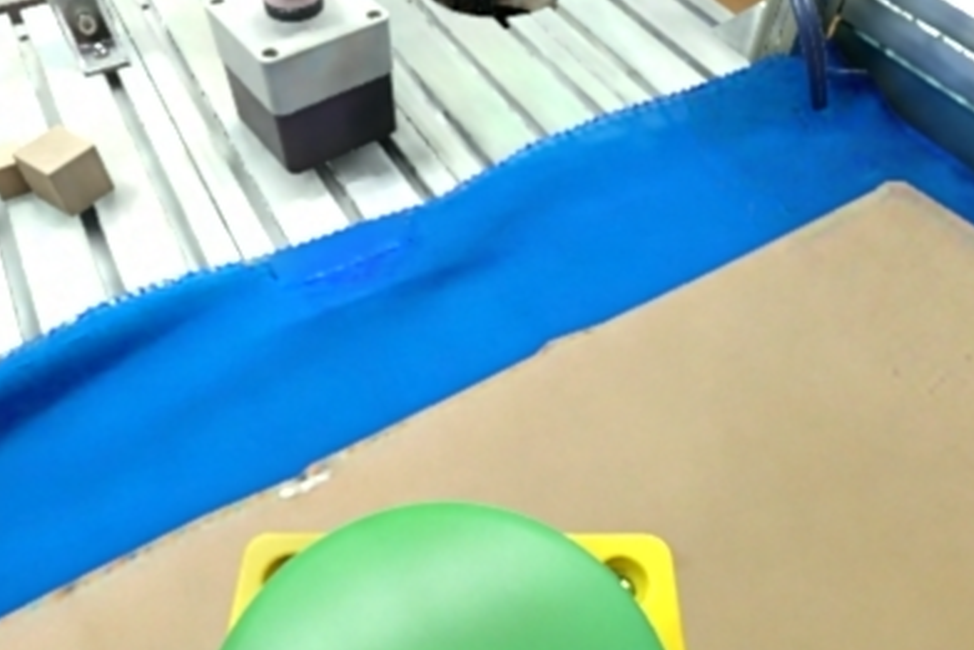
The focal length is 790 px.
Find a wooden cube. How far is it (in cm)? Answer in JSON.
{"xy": [75, 170], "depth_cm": 39.3}
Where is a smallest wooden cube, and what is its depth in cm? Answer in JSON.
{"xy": [13, 180], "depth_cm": 40.6}
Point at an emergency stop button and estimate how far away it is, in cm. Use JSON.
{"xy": [317, 28], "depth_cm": 38.6}
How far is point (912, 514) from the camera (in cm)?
29.6
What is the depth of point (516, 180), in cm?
41.8
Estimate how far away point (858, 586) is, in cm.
27.9
